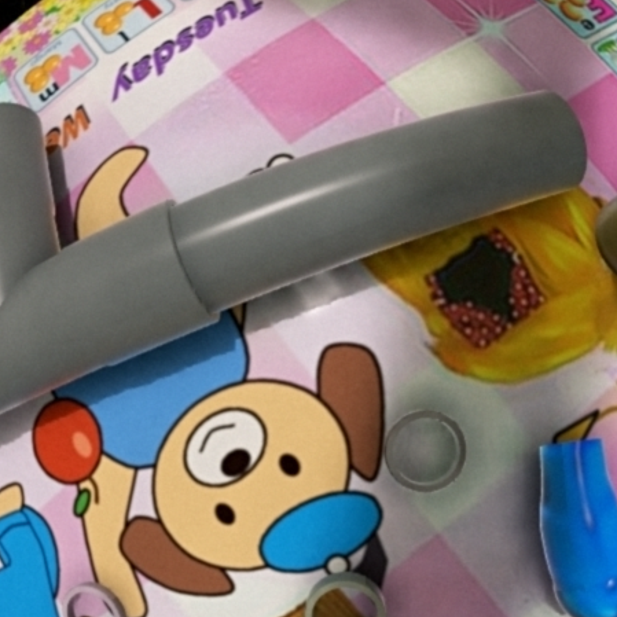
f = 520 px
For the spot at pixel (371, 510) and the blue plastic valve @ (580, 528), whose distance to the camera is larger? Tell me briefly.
That's the spot at pixel (371, 510).
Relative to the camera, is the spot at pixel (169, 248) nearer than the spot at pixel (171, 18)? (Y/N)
Y
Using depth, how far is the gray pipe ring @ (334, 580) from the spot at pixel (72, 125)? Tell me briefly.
186 mm or so.
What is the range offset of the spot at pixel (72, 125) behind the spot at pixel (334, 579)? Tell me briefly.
Roughly 45 mm farther from the camera.
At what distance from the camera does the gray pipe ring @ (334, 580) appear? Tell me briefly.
Close to 133 mm.
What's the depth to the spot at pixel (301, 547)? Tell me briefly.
The camera is 144 mm from the spot at pixel (301, 547).
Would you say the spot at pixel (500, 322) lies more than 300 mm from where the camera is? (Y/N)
N
